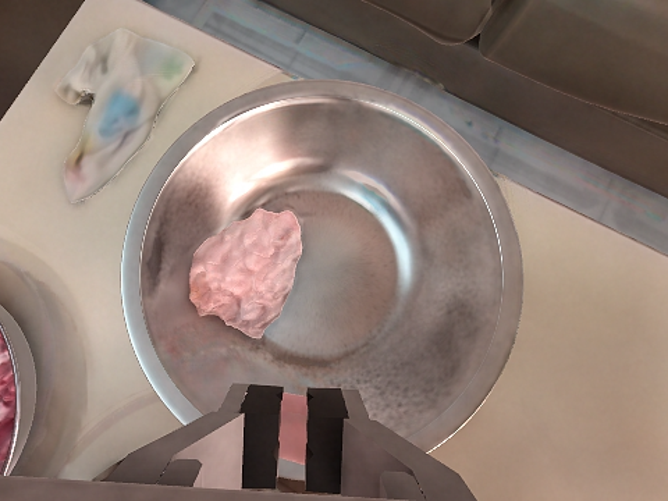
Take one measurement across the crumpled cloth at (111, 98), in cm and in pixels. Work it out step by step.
Physical size ~ 17.5 cm
Opposite edges: (62, 177), (148, 39)
Size in pixels = sqrt((148 - 62)**2 + (177 - 39)**2) = 163 px
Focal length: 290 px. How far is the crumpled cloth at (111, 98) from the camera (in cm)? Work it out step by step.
Distance from the camera = focal length * physical size / size in pixels = 290 * 17.5 / 163 = 31.1 cm
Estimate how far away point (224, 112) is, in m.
0.23
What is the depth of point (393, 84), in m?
0.80
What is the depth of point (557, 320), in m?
0.28
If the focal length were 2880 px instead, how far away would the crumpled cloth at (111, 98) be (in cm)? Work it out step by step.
Distance from the camera = focal length * physical size / size in pixels = 2880 * 17.5 / 163 = 309.2 cm
